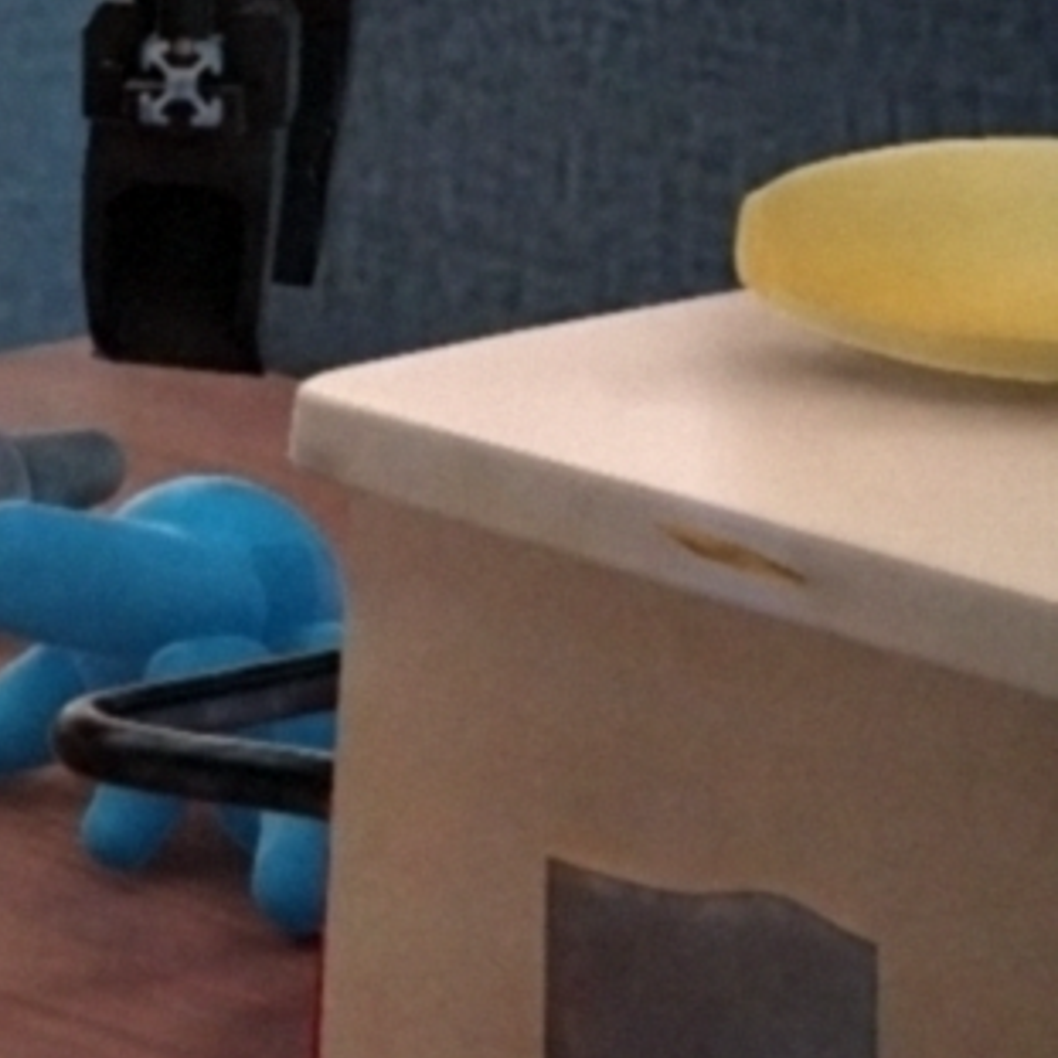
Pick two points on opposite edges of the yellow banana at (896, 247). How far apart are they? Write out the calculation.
Actual span ≈ 2.4 cm
Edges: (896, 147), (896, 357)
Span in the image = 357 − 147 = 210 px
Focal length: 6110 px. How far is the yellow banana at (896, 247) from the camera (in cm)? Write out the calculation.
Depth = focal length × actual span ÷ span in the image = 6110 × 2.4 ÷ 210 = 69.8 cm
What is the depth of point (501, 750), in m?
0.692
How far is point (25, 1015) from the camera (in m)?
0.789
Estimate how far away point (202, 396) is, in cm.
112.5
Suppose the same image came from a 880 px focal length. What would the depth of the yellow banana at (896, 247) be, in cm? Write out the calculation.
Depth = focal length × actual span ÷ span in the image = 880 × 2.4 ÷ 210 = 10.1 cm
